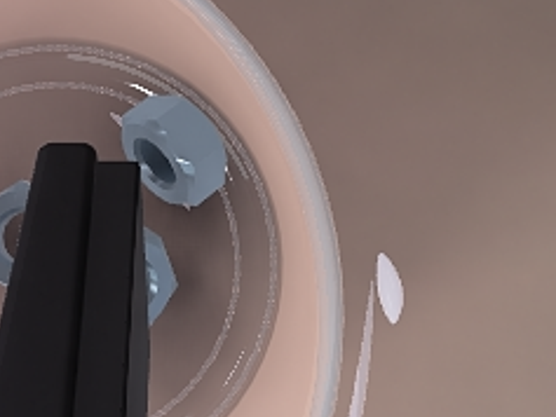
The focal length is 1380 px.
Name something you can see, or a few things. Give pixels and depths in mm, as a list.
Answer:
- nut (158, 139): 234 mm

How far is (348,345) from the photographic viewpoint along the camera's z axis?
25.6cm

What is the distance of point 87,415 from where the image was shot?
3.23 inches

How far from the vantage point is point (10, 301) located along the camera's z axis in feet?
0.285

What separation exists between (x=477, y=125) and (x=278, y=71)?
0.038 metres

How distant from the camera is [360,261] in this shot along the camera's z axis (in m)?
0.256

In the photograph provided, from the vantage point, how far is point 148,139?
236 mm

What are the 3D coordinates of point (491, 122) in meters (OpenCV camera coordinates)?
(0.040, -0.016, 0.258)

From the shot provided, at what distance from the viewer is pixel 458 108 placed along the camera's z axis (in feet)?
0.845

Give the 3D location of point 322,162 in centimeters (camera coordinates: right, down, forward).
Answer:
(0.8, -0.9, 25.6)

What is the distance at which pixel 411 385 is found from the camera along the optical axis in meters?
0.257

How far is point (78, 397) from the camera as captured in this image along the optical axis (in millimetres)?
83
